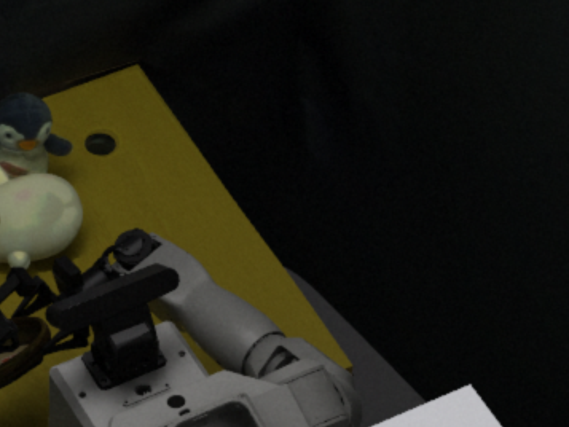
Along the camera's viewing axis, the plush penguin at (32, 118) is 15 ft out.
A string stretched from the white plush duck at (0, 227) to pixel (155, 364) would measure 4 ft.
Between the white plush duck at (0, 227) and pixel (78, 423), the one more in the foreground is pixel (78, 423).
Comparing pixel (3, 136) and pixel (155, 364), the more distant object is pixel (3, 136).
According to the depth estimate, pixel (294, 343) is 13 ft from the camera.
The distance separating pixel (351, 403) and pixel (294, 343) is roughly 1 ft.
